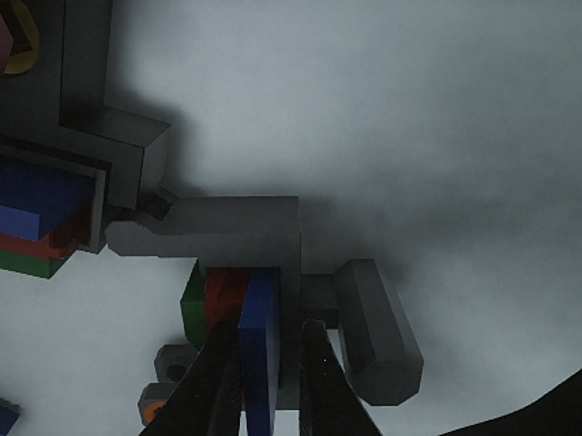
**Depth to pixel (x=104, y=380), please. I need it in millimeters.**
184mm.

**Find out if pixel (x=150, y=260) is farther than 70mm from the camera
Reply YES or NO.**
YES.

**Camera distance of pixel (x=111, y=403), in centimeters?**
19.0cm.

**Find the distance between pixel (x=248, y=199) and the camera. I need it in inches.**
5.6in.

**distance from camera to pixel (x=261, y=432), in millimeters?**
120mm.

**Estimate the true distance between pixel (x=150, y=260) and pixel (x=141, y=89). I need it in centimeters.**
6.4cm.

